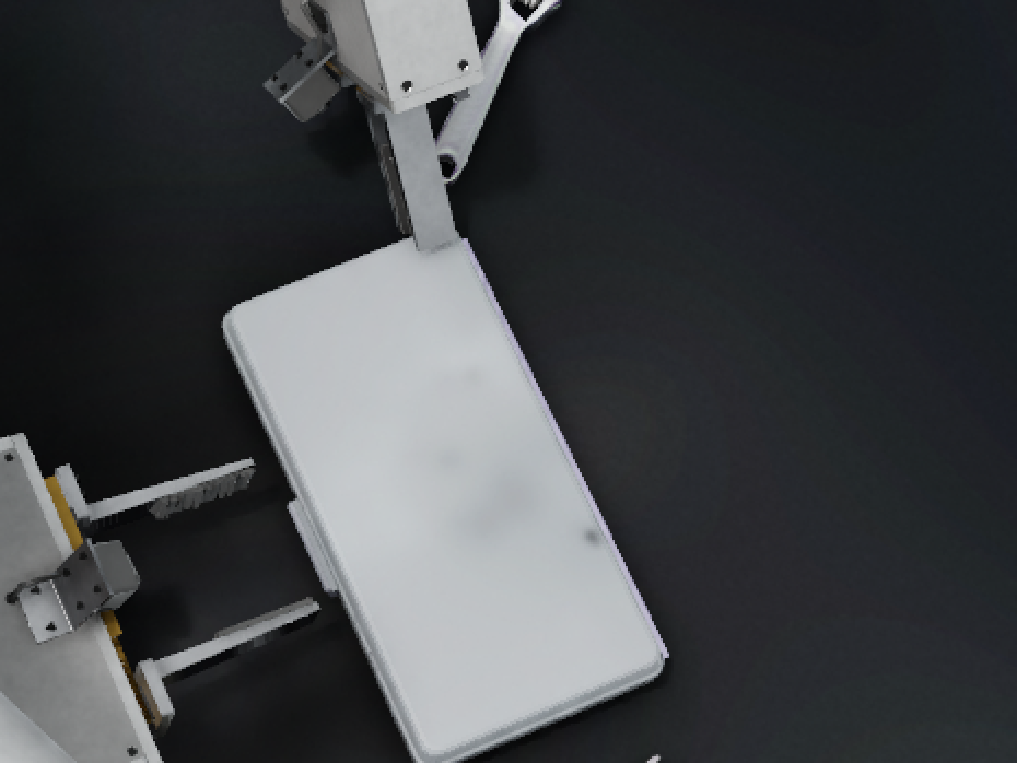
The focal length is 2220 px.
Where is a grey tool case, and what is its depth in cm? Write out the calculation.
Position in the image: (421, 390)
Endpoints: (326, 270), (547, 725)
Size in pixels = √((547 − 326)² + (725 − 270)²) = 506 px
True size ≈ 24.3 cm
Depth = focal length × true size ÷ size in pixels = 2220 × 24.3 ÷ 506 = 106.6 cm
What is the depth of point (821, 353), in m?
1.101
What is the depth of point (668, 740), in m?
1.042
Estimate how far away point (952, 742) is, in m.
1.044
